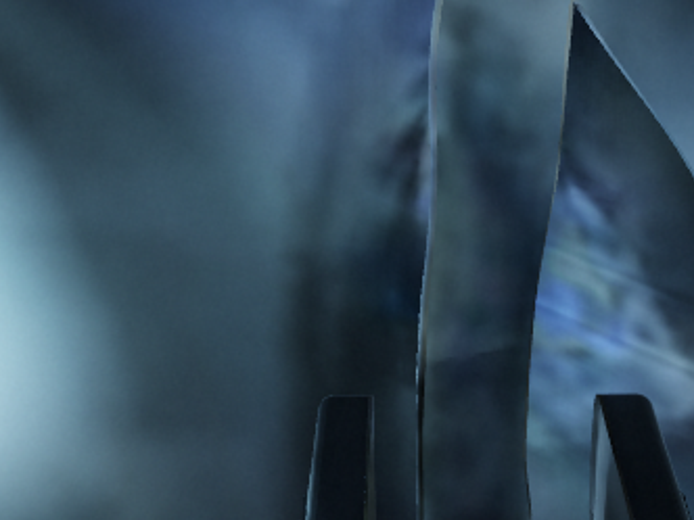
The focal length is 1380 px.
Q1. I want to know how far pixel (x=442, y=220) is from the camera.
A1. 16.7 cm

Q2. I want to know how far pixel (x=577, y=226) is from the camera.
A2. 19.8 cm

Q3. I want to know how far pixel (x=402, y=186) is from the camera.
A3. 20.1 cm

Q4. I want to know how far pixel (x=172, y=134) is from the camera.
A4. 20.5 cm

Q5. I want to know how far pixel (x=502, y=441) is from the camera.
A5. 18.4 cm

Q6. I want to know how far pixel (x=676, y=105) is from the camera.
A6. 16.6 cm

